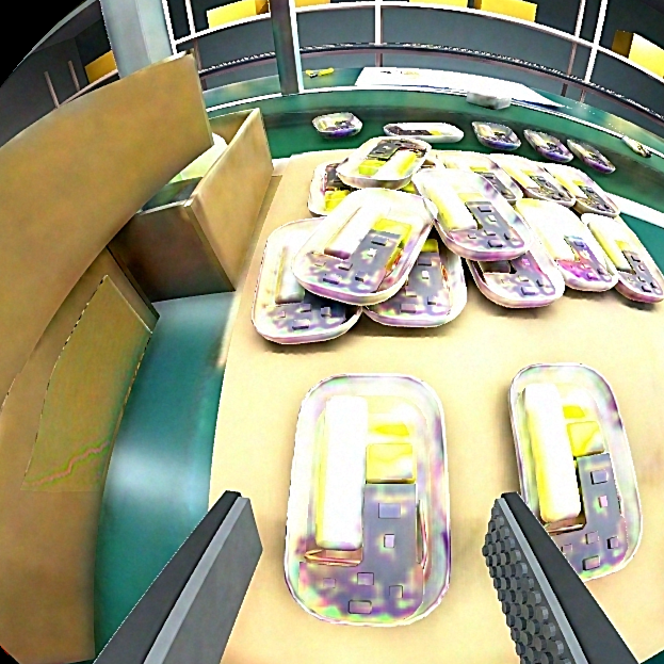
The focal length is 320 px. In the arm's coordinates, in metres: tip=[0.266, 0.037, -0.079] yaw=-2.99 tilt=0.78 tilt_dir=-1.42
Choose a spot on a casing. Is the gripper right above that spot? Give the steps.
Casing: at (575, 443)
Where the gripper would land: (371, 518)
Error right in the picture ≈ 0.078 m
Error up in the picture ≈ 0.022 m
Picture right, in the arm's axes = (cos(yaw), sin(yaw)) = (cos(-2.99), sin(-2.99)) = (-0.989, -0.151)
Picture up, in the arm's axes = (-sin(yaw), cos(yaw)) = (0.151, -0.989)
Move = error right × picture right + error up × picture up = 0.078 × (-0.989, -0.151) + 0.022 × (0.151, -0.989) = (-0.074, -0.034) m
Goal = tip + move = (0.266, 0.037) + (-0.074, -0.034) = (0.192, 0.003) m
Length of the move = √((-0.074)² + (-0.034)²) = 0.081 m
Lined up (within 0.02 m)? 0.081 ≥ 0.02, so no
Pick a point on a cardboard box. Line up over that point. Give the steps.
Cardboard box: at (93, 150)
Where the gripper would land: (371, 518)
Error right in the picture ≈ -0.111 m
Error up in the picture ≈ 0.104 m
Picture right, in the arm's axes = (cos(yaw), sin(yaw)) = (cos(-2.99), sin(-2.99)) = (-0.989, -0.151)
Picture up, in the arm's axes = (-sin(yaw), cos(yaw)) = (0.151, -0.989)
Move = error right × picture right + error up × picture up = -0.111 × (-0.989, -0.151) + 0.104 × (0.151, -0.989) = (0.125, -0.086) m
Goal = tip + move = (0.266, 0.037) + (0.125, -0.086) = (0.391, -0.049) m
Length of the move = √(0.125² + (-0.086)²) = 0.152 m
Already lined up (within 0.02 m)? 0.152 ≥ 0.02, so no
